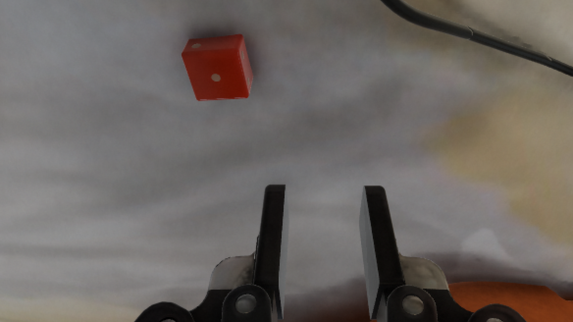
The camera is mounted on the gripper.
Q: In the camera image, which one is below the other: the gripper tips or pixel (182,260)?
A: In the camera image, pixel (182,260) is below the gripper tips.
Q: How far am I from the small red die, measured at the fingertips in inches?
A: Distance is 2.2 inches.
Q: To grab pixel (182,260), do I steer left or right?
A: Left!
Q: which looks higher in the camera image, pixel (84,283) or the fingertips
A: In the camera image, the fingertips appear higher than pixel (84,283).
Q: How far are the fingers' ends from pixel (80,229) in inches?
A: 4.8 inches from the fingertips.
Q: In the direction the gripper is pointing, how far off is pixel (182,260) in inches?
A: 0.9 inches from the fingertips.
